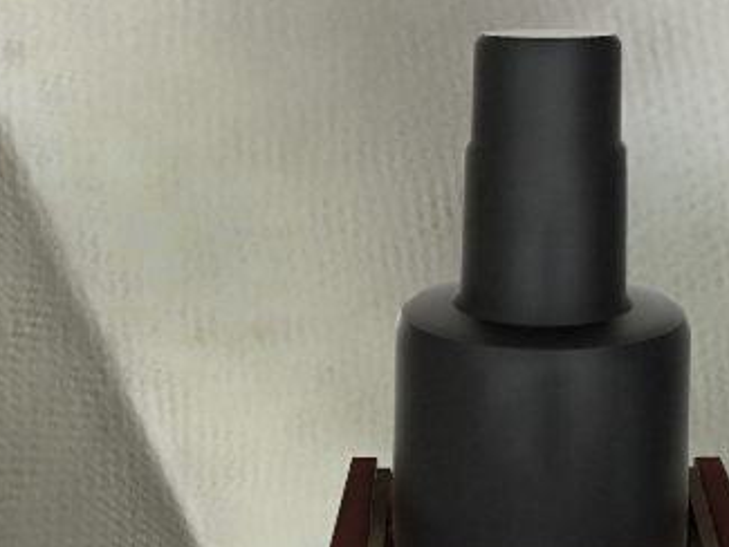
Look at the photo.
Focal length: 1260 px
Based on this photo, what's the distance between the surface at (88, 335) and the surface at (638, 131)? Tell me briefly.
I get 12 cm.
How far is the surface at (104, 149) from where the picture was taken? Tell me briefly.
The surface at (104, 149) sits about 27 cm away.
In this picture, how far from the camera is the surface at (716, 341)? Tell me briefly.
I'd estimate 26 cm.
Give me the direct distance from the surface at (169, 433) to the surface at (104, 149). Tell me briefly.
About 7 cm.
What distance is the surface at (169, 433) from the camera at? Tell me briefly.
Somewhere near 29 cm.
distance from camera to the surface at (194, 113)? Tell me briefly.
26 cm.
